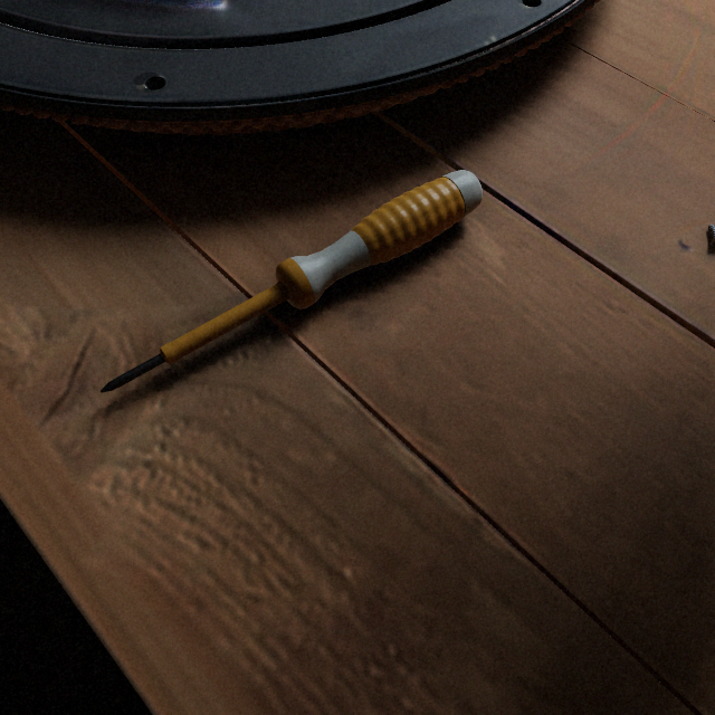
<question>Report the point-to-point distance between the yellow screwdriver at [377, 231] and the point at [301, 393]. Report lengths in inches. No need to be exact.</question>
<answer>2 in</answer>
<question>Report the point-to-point distance between the point at [15, 713] and the point at [165, 111]. Report lengths in inches. No need to be exact.</question>
<answer>22 in</answer>
<question>Report the point-to-point distance between the point at [565, 544] and the point at [609, 475]. Report lengths in inches. No need to be exact.</question>
<answer>1 in</answer>
<question>How far does the yellow screwdriver at [377, 231] lie from the point of view of this shot in inches? No need to be exact.</question>
<answer>9 in</answer>
